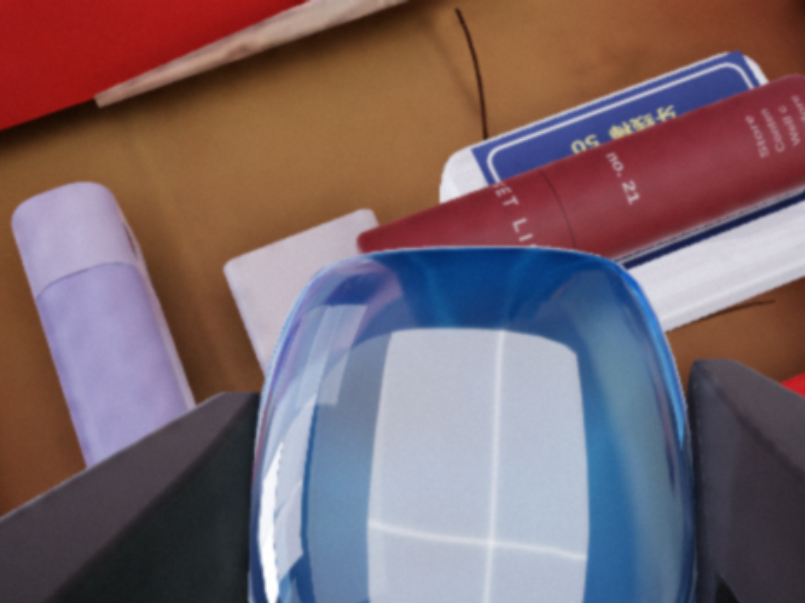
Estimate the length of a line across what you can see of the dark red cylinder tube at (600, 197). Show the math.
Physical span ≈ 2.2 cm
Opposite edges: (583, 150), (623, 257)
Apparent span = sqrt((623 - 583)^2 + (257 - 150)^2) = 114 px
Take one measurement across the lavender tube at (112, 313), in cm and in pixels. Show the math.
Physical span ≈ 2.4 cm
Opposite edges: (47, 336), (157, 299)
Apparent span = sqrt((157 - 47)^2 + (336 - 299)^2) = 116 px
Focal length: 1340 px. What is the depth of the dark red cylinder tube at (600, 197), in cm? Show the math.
Depth = focal length * physical span / apparent span = 1340 * 2.2 / 114 = 25.9 cm
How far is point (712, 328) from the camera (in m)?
0.290
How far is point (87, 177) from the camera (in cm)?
30.5
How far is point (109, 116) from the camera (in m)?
0.312
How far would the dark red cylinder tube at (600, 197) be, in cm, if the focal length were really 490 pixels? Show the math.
Depth = focal length * physical span / apparent span = 490 * 2.2 / 114 = 9.5 cm
